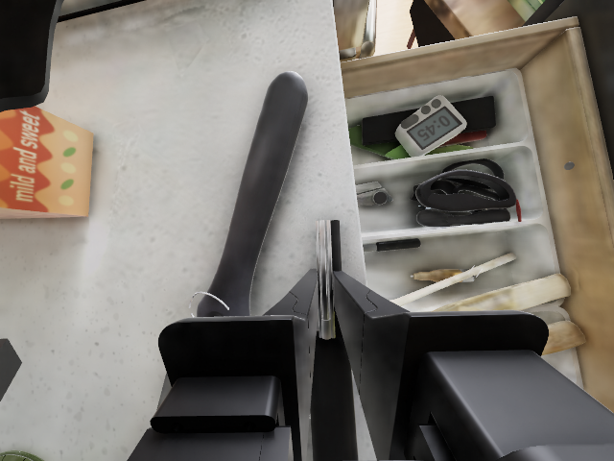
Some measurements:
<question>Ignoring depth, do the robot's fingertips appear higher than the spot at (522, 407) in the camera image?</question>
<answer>Yes.</answer>
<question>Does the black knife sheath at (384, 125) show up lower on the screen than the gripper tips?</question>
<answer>No.</answer>
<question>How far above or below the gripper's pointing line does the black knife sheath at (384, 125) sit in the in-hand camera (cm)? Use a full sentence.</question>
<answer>In the eye-in-hand camera, the up/down gap between the gripper's aim and the black knife sheath at (384, 125) is 13.1 cm up.</answer>
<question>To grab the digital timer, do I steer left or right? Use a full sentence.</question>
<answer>Relative to my fingers, the digital timer is on my right.</answer>
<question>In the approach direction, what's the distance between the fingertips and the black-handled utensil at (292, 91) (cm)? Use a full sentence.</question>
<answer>Only counting the approach direction, the black-handled utensil at (292, 91) is forward of the fingertip plane by 3.4 cm.</answer>
